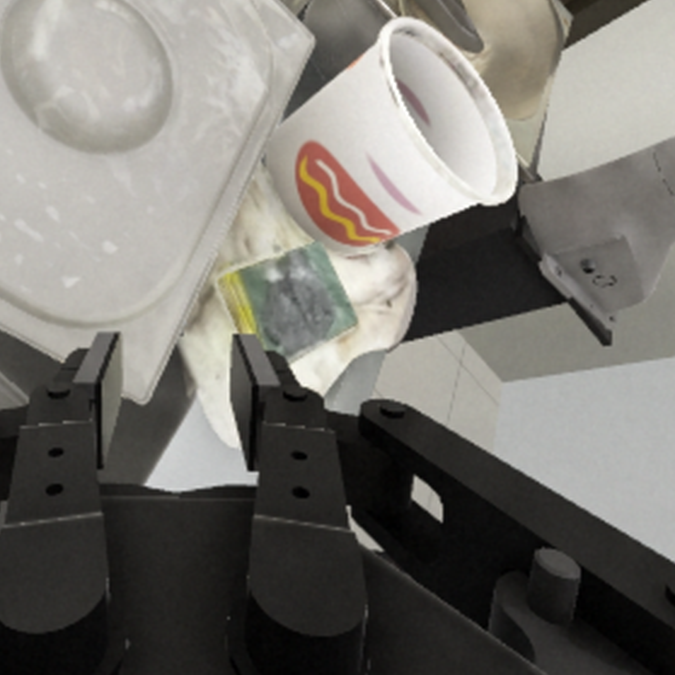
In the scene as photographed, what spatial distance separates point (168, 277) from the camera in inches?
11.83

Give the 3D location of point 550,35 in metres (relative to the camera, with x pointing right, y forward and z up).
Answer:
(0.223, 0.640, 0.351)

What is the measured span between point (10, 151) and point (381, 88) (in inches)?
9.32

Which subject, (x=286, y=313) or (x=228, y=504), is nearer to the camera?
(x=228, y=504)

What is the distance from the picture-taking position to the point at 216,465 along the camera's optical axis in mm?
319

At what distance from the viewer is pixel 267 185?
1.333ft

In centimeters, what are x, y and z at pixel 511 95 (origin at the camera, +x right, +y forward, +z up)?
(16.7, 59.3, 26.3)

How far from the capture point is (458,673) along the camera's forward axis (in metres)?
0.07

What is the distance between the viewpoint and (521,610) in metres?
0.09

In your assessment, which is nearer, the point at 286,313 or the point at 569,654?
the point at 569,654

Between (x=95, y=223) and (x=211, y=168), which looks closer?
(x=95, y=223)

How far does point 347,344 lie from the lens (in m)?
0.41

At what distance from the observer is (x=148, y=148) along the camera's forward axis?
11.38 inches

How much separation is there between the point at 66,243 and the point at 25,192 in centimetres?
3.6

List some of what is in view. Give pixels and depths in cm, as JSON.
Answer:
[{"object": "printed tub", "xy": [344, 189], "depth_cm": 38.4}, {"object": "steel pan", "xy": [521, 93], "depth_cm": 58.8}]

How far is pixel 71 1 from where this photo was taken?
23.8 cm

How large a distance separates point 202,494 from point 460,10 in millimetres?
757

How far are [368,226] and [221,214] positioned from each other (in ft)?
0.40
